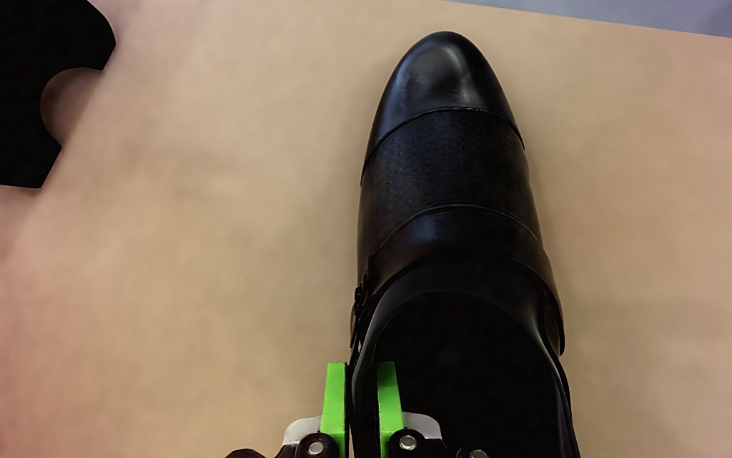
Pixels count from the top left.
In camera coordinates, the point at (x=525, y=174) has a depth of 17 cm.
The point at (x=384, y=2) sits 29 cm from the camera.
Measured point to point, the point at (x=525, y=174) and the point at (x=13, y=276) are 40 cm apart.
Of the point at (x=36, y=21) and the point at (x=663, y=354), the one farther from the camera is the point at (x=36, y=21).
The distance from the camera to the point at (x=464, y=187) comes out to 15 cm.
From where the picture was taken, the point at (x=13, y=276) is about 33 cm away.
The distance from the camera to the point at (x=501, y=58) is 25 cm.
